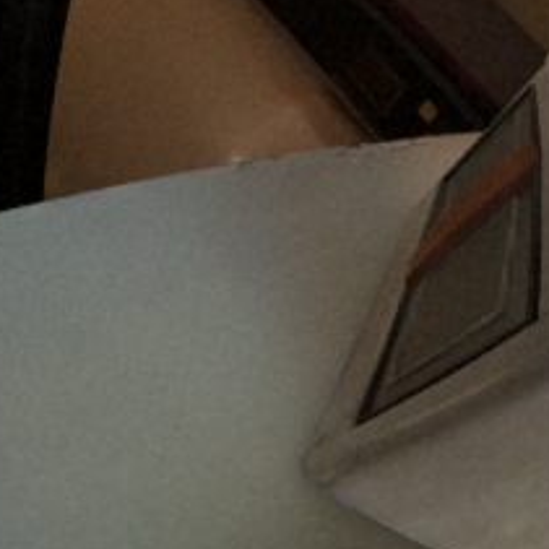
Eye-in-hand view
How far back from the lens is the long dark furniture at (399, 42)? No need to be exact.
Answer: 167cm
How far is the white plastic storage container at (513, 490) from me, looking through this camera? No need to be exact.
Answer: 24cm
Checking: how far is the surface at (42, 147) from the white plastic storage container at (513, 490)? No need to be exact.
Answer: 62cm
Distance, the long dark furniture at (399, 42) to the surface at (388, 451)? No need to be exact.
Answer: 176cm
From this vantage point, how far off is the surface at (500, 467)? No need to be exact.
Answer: 23cm
